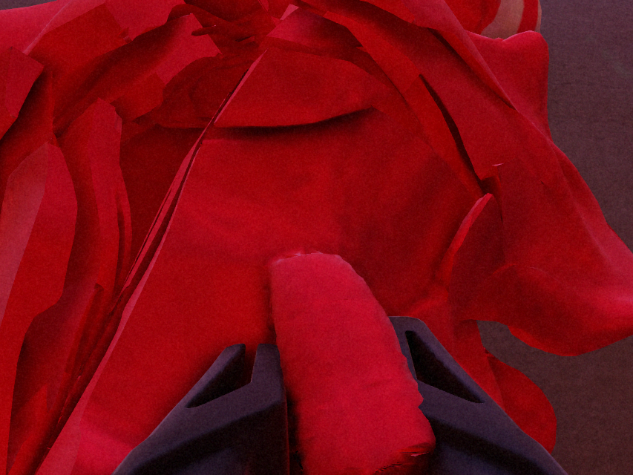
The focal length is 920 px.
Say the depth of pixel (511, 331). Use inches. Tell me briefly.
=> In camera coordinates, pixel (511, 331) has a depth of 5.4in.
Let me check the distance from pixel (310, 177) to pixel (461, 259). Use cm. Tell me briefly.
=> Taking depth into account, pixel (310, 177) and pixel (461, 259) are 2.4cm apart.
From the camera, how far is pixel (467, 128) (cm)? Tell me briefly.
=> From where the picture was taken, pixel (467, 128) is about 12.3cm away.
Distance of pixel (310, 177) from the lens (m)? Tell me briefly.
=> Looking through the camera, pixel (310, 177) is about 0.098m away.
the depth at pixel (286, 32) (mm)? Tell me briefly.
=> Along the camera's viewing axis, pixel (286, 32) is 126mm out.
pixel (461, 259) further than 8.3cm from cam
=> yes
